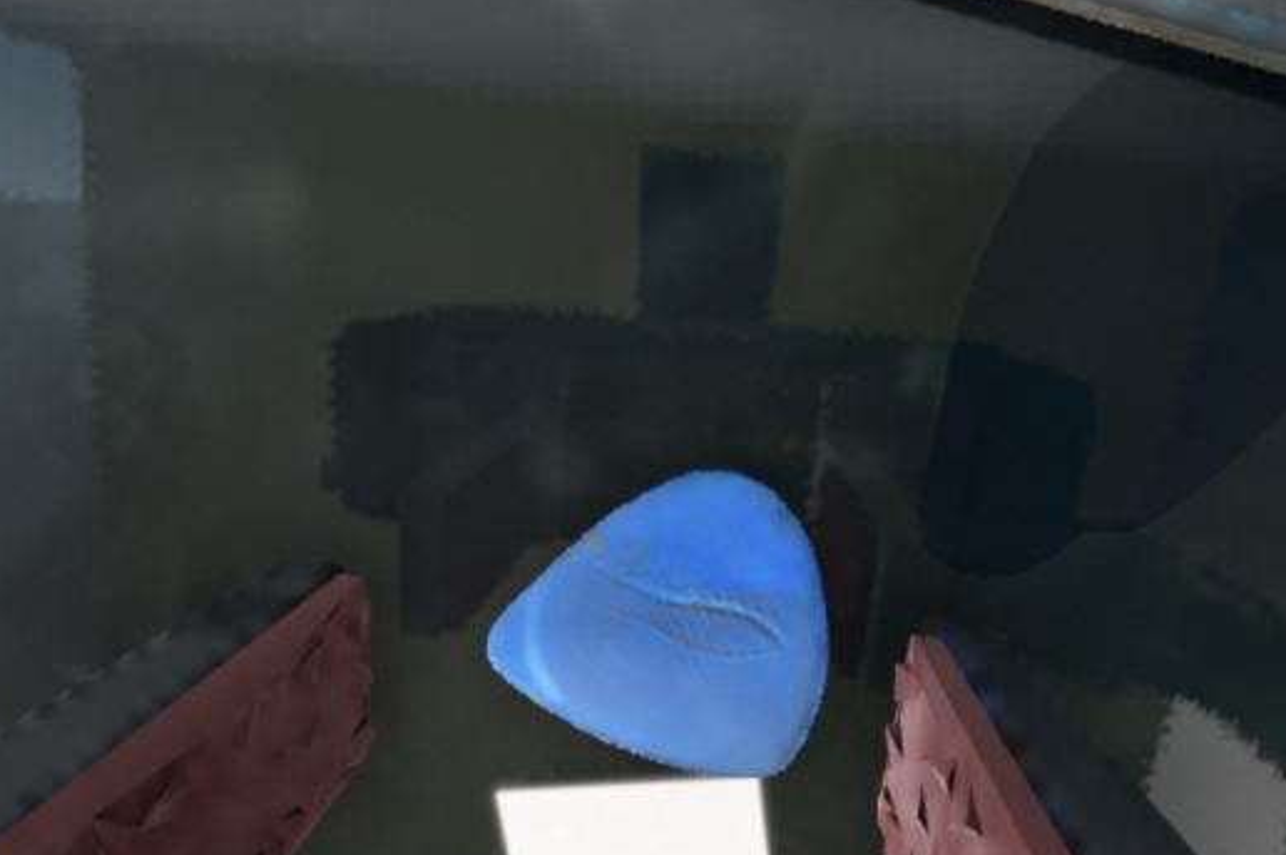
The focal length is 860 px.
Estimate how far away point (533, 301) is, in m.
0.077
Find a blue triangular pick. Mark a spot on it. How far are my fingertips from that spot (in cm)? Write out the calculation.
Where the fingertips would meet: at (623, 698), depth ≈ 7.2 cm
Blue triangular pick: at (672, 664), depth ≈ 8.2 cm
Ahead = object depth - fingertip depth = 8.2 - 7.2 = 1.0 cm
Right of the fingertips ≈ 0.5 cm
Down from the fingertips ≈ -0.1 cm
Total distance = √(ahead² + right² + down²) = √(1.0² + 0.5² + (-0.1)²) = 1.1 cm
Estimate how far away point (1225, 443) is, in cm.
7.3
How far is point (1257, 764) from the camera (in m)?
0.080
